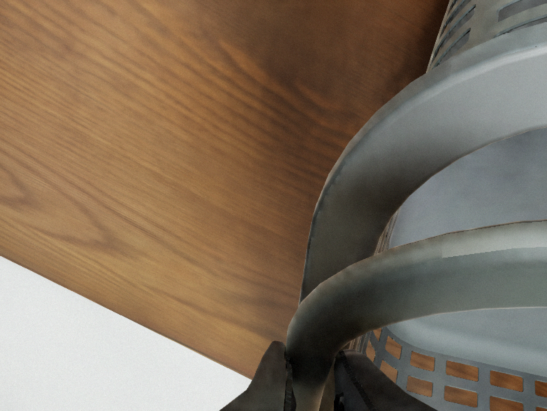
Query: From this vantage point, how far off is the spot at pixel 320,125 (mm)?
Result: The spot at pixel 320,125 has a depth from the camera of 474 mm.
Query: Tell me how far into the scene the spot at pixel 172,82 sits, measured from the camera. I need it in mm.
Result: The spot at pixel 172,82 appears at a camera distance of 480 mm.
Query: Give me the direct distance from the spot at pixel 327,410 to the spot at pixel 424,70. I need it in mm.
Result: The estimated distance from the spot at pixel 424,70 to the spot at pixel 327,410 is 275 mm.
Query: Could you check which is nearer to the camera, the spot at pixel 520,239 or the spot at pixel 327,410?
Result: Of the spot at pixel 520,239 and the spot at pixel 327,410, the camera is closer to the spot at pixel 520,239.
